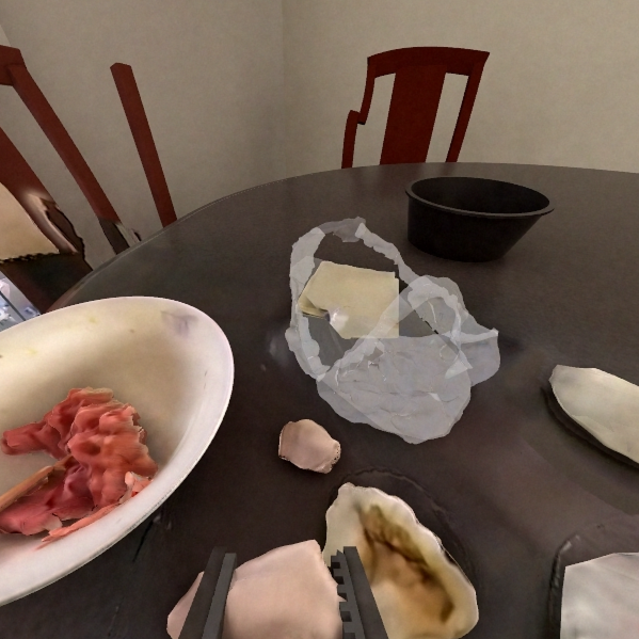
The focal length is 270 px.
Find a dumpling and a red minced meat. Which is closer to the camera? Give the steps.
Dumpling: pixel (282, 627), depth ≈ 5.5 cm
Red minced meat: pixel (106, 451), depth ≈ 14.2 cm
Depths: 5.5 < 14.2
Closer: dumpling
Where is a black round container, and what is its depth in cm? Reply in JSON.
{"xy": [434, 209], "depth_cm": 32.2}
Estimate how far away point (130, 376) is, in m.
0.209
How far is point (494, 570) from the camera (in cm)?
13.2
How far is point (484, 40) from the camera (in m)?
1.125
